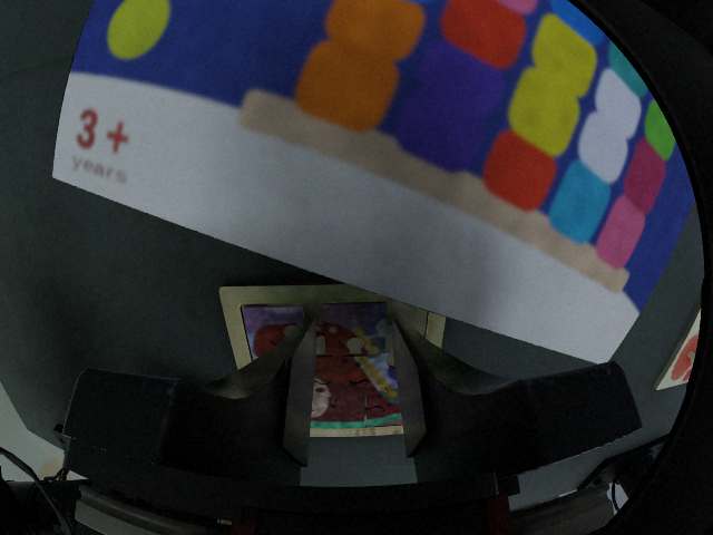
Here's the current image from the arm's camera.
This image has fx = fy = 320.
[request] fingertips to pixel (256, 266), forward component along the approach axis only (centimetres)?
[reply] approx. 1.6 cm
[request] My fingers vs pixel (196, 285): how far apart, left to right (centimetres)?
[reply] 7.7 cm to the left
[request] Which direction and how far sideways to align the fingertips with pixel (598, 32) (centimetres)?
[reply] 7.3 cm to the right
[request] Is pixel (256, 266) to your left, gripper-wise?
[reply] yes
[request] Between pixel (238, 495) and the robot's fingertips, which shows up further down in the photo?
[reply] pixel (238, 495)
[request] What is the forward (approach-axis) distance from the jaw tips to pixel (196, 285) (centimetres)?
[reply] approx. 1.2 cm
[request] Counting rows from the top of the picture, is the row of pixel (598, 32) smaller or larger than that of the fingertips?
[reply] smaller
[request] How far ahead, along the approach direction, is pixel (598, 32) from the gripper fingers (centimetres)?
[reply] approx. 0.6 cm
